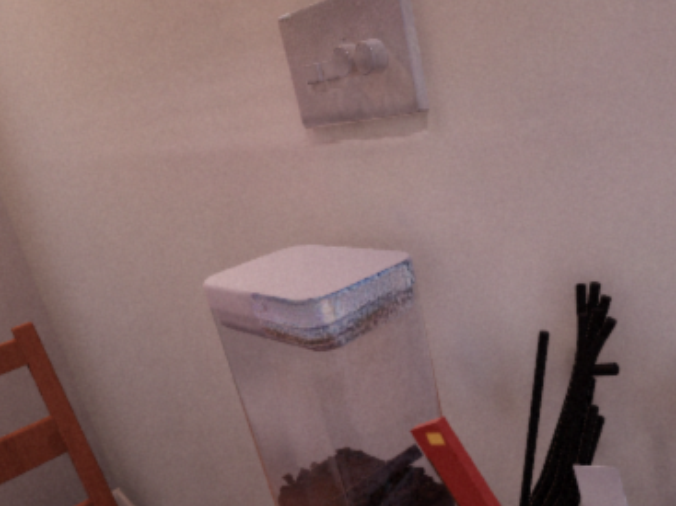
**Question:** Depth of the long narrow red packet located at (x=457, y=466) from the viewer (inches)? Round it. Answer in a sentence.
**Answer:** The range from the camera to the long narrow red packet located at (x=457, y=466) is 13 inches.

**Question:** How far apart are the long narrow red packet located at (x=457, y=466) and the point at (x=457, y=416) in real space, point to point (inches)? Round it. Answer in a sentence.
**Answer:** The distance from the long narrow red packet located at (x=457, y=466) to the point at (x=457, y=416) is 7 inches.

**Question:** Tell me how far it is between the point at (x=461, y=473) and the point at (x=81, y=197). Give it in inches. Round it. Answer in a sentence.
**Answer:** The real-world distance between the point at (x=461, y=473) and the point at (x=81, y=197) is approximately 42 inches.

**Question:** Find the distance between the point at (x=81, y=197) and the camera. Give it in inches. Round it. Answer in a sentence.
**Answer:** The image puts the point at (x=81, y=197) at a depth of 49 inches.

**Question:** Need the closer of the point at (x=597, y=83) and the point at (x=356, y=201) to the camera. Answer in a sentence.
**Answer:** For the point at (x=597, y=83) versus the point at (x=356, y=201), closer to the camera is the point at (x=597, y=83).

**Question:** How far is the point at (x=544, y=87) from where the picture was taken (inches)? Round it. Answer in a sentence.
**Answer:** The point at (x=544, y=87) is at a depth of 14 inches.

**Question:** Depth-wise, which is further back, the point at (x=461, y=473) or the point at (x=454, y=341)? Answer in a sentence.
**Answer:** Comparing the point at (x=461, y=473) with the point at (x=454, y=341), the object at greater depth is the point at (x=454, y=341).

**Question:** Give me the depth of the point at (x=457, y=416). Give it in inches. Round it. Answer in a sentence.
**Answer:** The distance between the camera and the point at (x=457, y=416) comes out to 20 inches.

